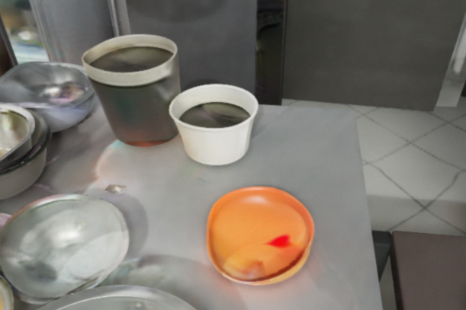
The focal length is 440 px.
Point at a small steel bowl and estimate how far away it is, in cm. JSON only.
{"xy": [64, 226], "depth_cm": 58.2}
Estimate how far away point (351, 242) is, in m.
0.600
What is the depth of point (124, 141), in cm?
75.1
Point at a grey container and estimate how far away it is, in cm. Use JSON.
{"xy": [134, 119], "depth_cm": 70.5}
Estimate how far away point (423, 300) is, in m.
0.662
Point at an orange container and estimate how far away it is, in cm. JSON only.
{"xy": [239, 225], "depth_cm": 61.9}
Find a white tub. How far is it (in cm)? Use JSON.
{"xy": [221, 114], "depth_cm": 74.2}
